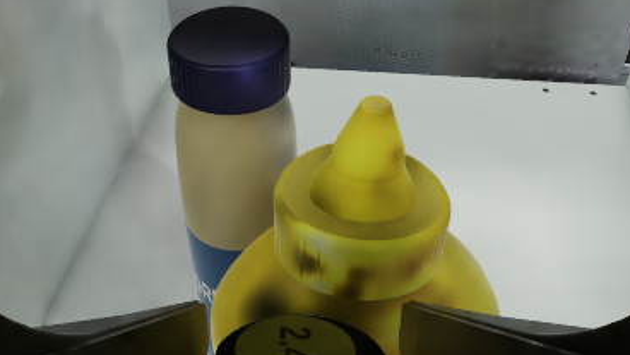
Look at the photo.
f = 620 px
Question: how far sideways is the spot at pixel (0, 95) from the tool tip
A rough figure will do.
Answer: 5 in to the left.

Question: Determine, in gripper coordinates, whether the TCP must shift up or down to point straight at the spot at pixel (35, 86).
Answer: Down.

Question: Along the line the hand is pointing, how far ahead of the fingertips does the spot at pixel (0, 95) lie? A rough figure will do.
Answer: 5 in.

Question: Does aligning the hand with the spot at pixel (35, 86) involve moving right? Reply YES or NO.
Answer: NO.

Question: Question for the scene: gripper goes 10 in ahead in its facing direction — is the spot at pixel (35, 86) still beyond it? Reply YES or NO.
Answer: NO.

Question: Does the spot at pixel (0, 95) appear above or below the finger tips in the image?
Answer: Above.

